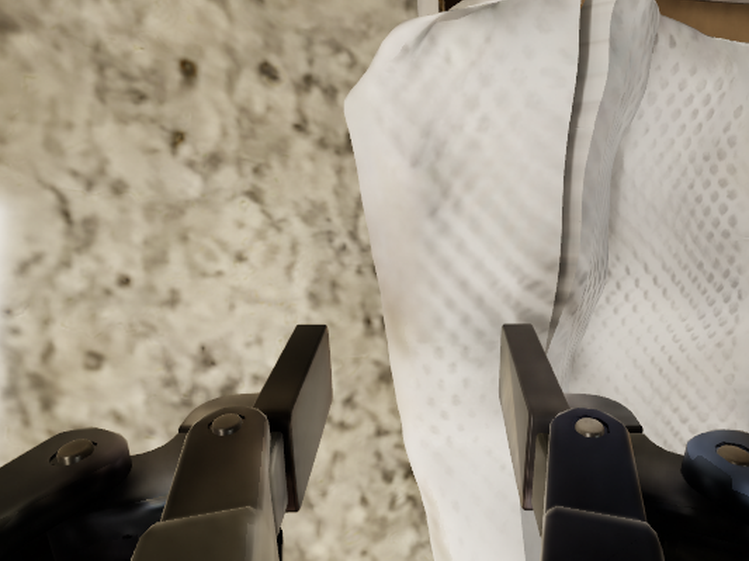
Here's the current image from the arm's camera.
Input: Say how far the tool tip is from the spot at pixel column 547, row 186. Measure in inches.
Output: about 2.1 inches
Input: From this vantage point, how far off is the spot at pixel column 212, row 135, in inches?
Output: about 6.6 inches
Input: Homework: given the wrist camera view, must the robot's hand move up or down to point directly at the spot at pixel column 212, row 135?
Output: up
Input: To line the hand up with the spot at pixel column 80, row 163, how far left or right, and how far up or down, in inches?
Output: left: 4.2 inches and up: 1.6 inches
